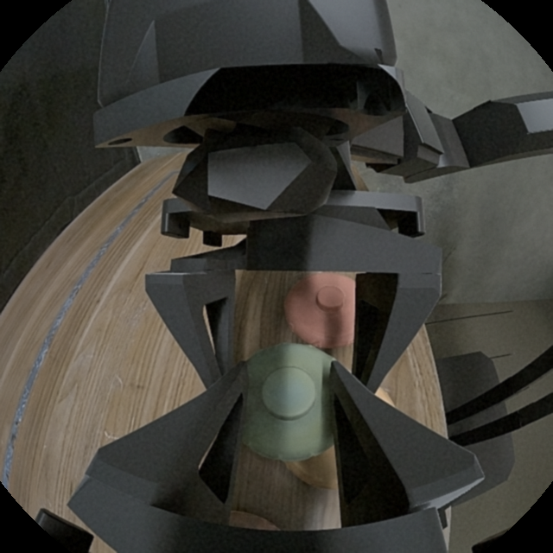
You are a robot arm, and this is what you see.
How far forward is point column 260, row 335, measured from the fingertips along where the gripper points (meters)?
0.101

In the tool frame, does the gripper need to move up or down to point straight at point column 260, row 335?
down

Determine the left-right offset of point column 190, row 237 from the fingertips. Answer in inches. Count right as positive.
-5.9

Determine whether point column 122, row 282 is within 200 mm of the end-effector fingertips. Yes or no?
no

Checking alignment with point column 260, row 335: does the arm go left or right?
left

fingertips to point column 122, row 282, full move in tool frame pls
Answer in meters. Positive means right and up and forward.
(-0.230, -0.033, 0.168)

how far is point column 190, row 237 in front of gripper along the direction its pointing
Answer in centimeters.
25.0

